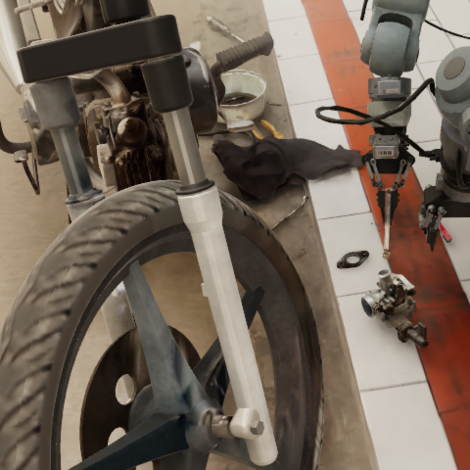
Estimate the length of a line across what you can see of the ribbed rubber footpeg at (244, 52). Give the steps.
Physical span ≈ 10.0 cm
Opposite edges: (220, 63), (274, 40)
Span in pixels = √((274 - 220)² + (63 - 40)²) = 59 px
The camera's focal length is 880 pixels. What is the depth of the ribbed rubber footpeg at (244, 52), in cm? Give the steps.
Depth = focal length × physical span / span in pixels = 880 × 10.0 / 59 = 149.2 cm
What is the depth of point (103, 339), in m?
1.471
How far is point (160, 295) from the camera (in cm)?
154.9
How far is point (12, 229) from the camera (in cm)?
170.6
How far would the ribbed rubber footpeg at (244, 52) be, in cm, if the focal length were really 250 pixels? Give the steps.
Depth = focal length × physical span / span in pixels = 250 × 10.0 / 59 = 42.4 cm
